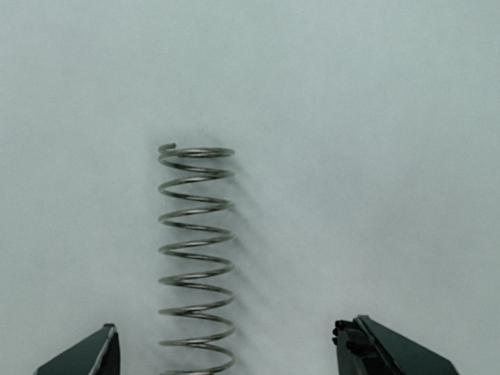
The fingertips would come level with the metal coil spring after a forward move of 3.1 cm.
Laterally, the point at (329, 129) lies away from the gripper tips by 2.2 cm to the right.
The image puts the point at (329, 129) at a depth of 15.4 cm.
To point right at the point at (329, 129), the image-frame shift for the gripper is up.
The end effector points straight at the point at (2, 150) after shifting 4.7 cm to the left and 1.1 cm up.
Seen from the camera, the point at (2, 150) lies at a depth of 15.3 cm.
